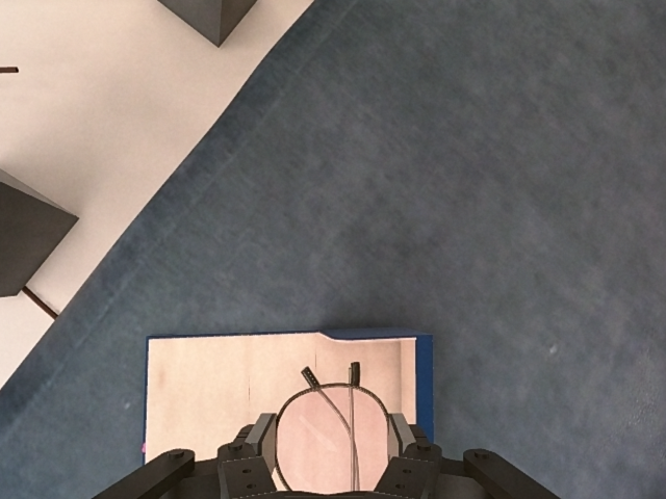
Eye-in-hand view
**Please give distance of pixel (509, 258) from pixel (305, 369).
1: 0.168 m
2: 0.037 m
3: 0.079 m**
1

**Please give distance of pixel (432, 303) from pixel (469, 489).
1: 0.142 m
2: 0.274 m**
1

**Please give distance of pixel (185, 457) from pixel (230, 206).
1: 0.134 m
2: 0.231 m**
1

**Give me the range from the camera to pixel (305, 369).
1: 0.198 m
2: 0.392 m
3: 0.775 m**
1

**Please compare pixel (185, 457) and pixel (432, 303) and say which is nearer to the camera.
1: pixel (432, 303)
2: pixel (185, 457)**
2

**For my depth test, please say which of pixel (509, 258) and pixel (469, 489) is the farther object.
1: pixel (469, 489)
2: pixel (509, 258)**
2

**which one is more distant pixel (230, 206) or pixel (561, 466)
1: pixel (561, 466)
2: pixel (230, 206)**
1

